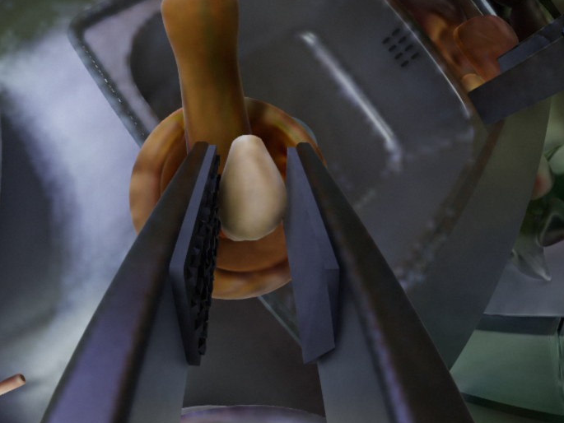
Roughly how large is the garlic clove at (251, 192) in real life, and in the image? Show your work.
Real span ≈ 2.7 cm
Opposite edges: (251, 134), (251, 240)
Apparent span = 240 − 134 = 106 px
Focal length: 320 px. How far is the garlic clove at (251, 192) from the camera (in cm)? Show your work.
Depth = focal length × real span / apparent span = 320 × 2.7 / 106 = 8.2 cm
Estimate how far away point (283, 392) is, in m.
0.203
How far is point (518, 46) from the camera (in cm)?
19.0
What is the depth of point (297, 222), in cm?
6.6
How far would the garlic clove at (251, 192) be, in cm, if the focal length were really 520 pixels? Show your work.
Depth = focal length × real span / apparent span = 520 × 2.7 / 106 = 13.2 cm
